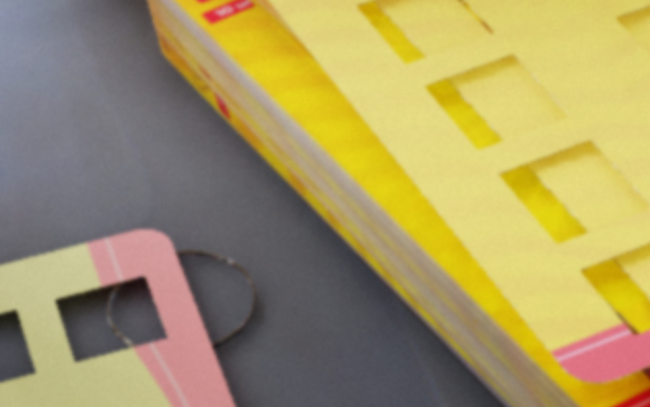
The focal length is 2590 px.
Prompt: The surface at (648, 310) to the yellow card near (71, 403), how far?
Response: ~21.3 cm

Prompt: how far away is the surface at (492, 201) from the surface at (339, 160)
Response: ~8.0 cm

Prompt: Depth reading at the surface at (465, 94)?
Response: ~89.9 cm

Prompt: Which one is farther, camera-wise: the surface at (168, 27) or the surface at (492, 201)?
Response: the surface at (168, 27)

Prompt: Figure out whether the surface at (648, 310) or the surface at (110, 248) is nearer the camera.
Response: the surface at (648, 310)

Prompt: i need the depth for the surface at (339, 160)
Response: ~91.3 cm

